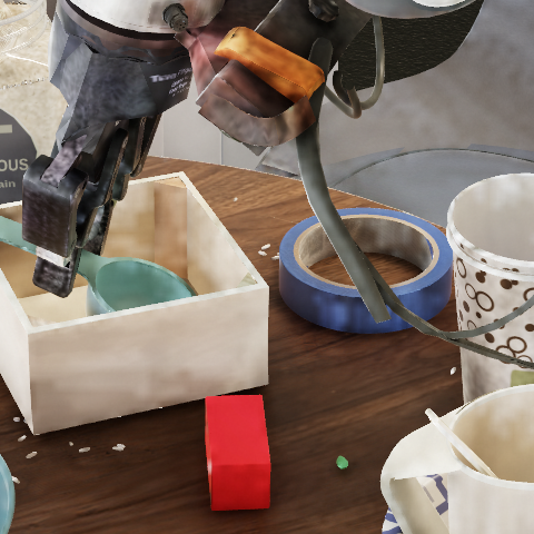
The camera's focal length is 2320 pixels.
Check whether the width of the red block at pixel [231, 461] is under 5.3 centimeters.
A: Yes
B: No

A

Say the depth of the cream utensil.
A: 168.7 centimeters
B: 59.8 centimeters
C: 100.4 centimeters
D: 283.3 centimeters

C

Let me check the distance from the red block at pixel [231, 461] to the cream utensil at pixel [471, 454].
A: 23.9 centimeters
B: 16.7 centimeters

B

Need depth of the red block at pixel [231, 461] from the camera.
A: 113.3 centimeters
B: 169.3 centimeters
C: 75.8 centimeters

A

